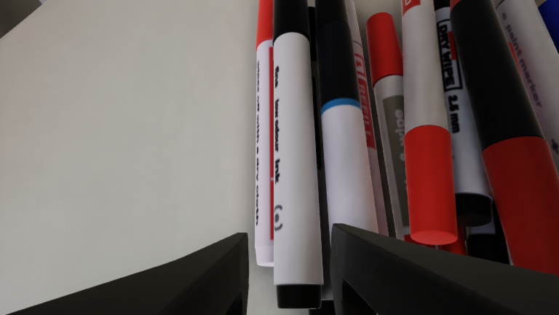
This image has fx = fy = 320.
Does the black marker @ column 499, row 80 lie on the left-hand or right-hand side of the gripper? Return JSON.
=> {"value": "right"}
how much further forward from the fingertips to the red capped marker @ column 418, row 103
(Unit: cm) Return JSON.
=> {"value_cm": 5.0}
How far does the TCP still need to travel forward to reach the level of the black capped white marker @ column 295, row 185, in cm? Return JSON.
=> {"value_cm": 2.9}
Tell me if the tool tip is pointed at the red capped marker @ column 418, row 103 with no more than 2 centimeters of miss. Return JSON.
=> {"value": false}
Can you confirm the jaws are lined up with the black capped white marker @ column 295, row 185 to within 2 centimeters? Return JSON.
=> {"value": true}
